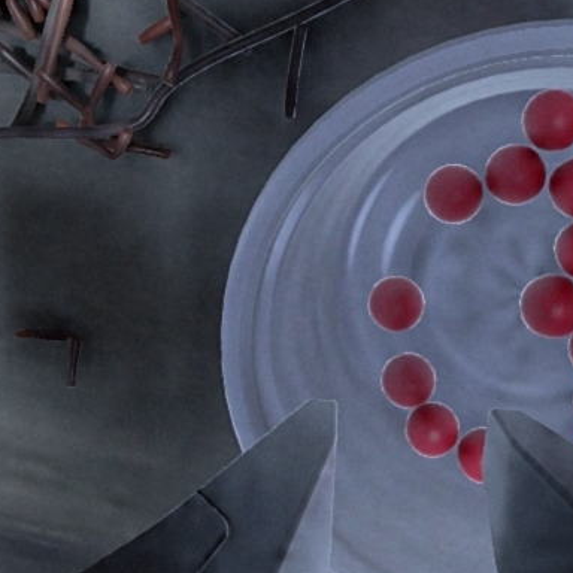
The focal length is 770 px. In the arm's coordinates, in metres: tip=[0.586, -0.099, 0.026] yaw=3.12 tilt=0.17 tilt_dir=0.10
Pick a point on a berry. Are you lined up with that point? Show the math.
Berry: pixel (400, 311)
Spot straight below the gripper: (440, 271)
Offset right in the picture: about -0.008 m
Offset up in the picture: about -0.006 m
Picture right, in the arm's axes = (cos(yaw), sin(yaw)) = (cos(3.12), sin(3.12)) = (-1.000, 0.022)
Picture up, in the arm's axes = (-sin(yaw), cos(yaw)) = (-0.022, -1.000)
Move = offset right * picture right + offset up * picture up = -0.008 * (-1.000, 0.022) + (-0.006) * (-0.022, -1.000) = (0.008, 0.006) m
Goal = tip + move = (0.586, -0.099) + (0.008, 0.006) = (0.594, -0.093) m
Distance to move = sqrt(0.008^2 + 0.006^2) = 0.010 m
Lined up (within 0.02 m)? 0.010 < 0.02, so yes
